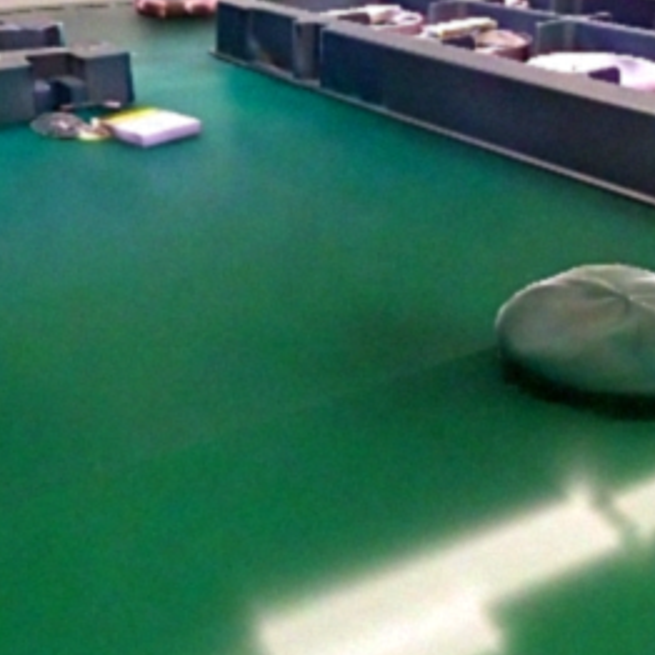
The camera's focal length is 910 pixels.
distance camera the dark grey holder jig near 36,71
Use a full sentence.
As far as I can tell, the dark grey holder jig near 36,71 is 11.6 inches from the camera.
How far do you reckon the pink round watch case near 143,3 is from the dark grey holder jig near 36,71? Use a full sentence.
The Euclidean distance from the pink round watch case near 143,3 to the dark grey holder jig near 36,71 measures 6.4 inches.
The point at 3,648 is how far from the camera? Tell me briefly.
The point at 3,648 is at a depth of 4.0 inches.
